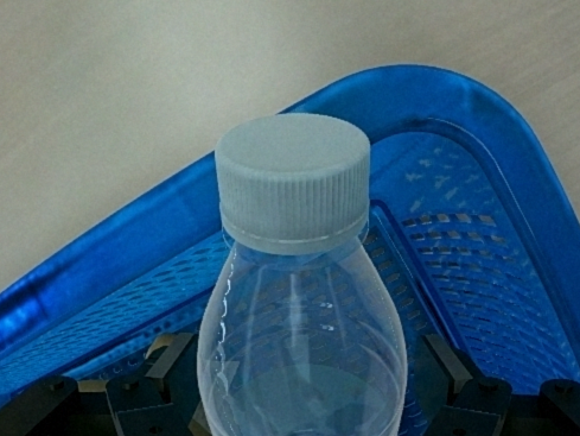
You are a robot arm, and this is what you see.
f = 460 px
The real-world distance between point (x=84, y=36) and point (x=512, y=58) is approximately 8.9 inches.
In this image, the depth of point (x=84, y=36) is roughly 8.8 inches.
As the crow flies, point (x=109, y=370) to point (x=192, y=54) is 7.1 inches.
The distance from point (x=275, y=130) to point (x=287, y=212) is 0.9 inches.
